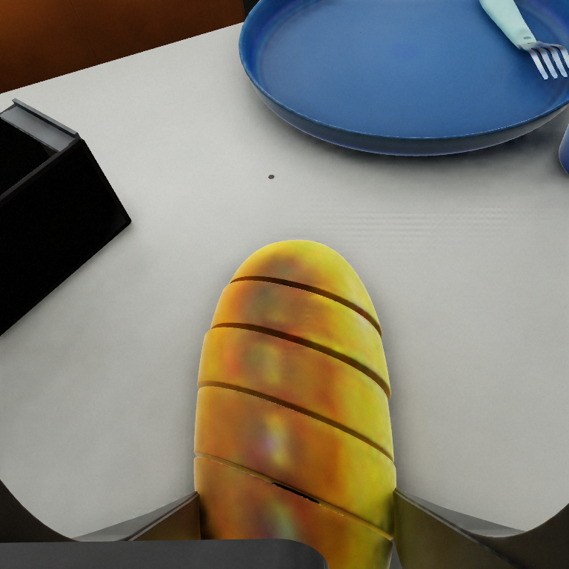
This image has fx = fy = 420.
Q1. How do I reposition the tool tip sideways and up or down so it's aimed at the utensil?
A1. 16.4 cm to the right and 16.4 cm up

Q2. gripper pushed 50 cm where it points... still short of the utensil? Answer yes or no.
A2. No

